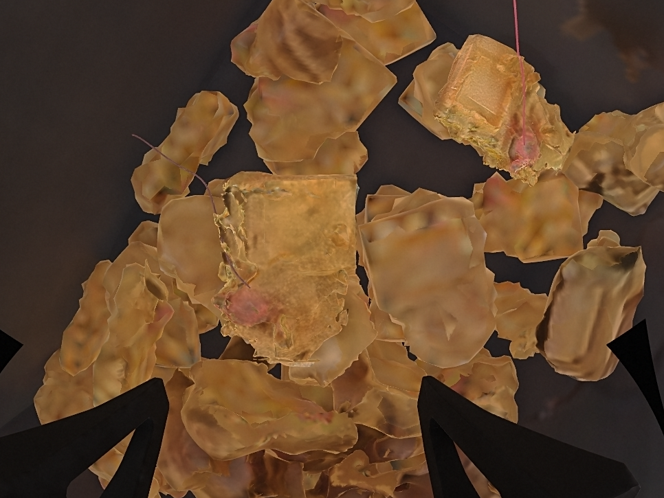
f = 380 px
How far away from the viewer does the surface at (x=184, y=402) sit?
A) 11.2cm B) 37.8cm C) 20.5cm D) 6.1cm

C)

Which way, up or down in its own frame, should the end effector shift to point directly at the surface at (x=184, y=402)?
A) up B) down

B)

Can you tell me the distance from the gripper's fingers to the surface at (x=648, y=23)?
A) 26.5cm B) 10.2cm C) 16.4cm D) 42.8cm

A)

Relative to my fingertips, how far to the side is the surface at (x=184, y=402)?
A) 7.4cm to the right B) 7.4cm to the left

B)

